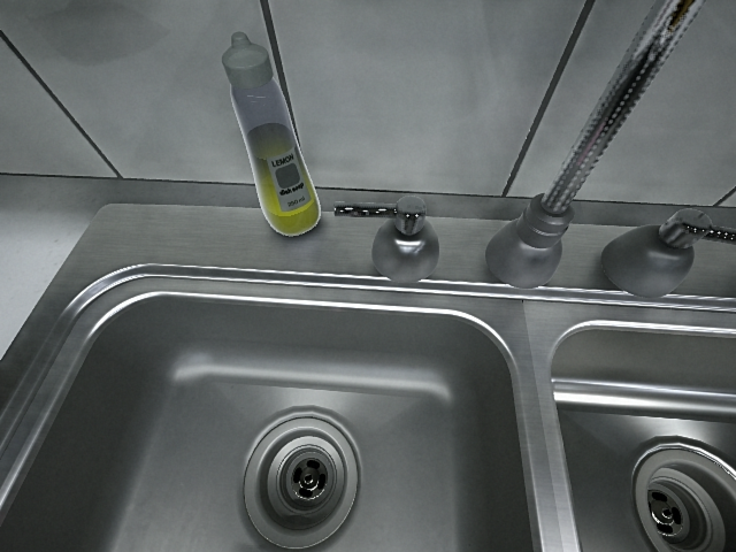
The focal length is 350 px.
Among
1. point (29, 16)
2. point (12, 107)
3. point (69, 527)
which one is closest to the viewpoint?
point (29, 16)

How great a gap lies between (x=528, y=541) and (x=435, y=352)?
17.0cm

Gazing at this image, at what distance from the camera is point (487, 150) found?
306 millimetres

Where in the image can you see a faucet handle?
[681, 229]

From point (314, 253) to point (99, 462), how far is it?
26.3cm

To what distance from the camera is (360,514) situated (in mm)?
329

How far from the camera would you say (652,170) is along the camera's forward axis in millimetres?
311

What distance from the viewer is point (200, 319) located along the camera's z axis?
1.130 feet

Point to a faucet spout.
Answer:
(623, 82)

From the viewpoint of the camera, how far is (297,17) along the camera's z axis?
230mm

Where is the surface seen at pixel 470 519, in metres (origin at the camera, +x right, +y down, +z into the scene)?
(0.092, 0.217, 0.311)

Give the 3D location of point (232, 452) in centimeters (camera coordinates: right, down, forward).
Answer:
(-13.9, 18.1, 35.7)

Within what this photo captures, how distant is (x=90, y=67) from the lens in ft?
0.888

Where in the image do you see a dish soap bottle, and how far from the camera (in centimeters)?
[275,137], 24.4 centimeters

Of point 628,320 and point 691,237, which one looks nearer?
point 691,237

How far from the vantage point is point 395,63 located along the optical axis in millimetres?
250

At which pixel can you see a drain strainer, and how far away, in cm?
(309, 470), 39.1 cm

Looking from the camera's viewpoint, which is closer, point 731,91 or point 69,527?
point 731,91

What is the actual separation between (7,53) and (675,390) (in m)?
0.674

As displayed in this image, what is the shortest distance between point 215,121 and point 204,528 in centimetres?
37.1

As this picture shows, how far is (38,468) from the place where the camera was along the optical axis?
0.835 ft
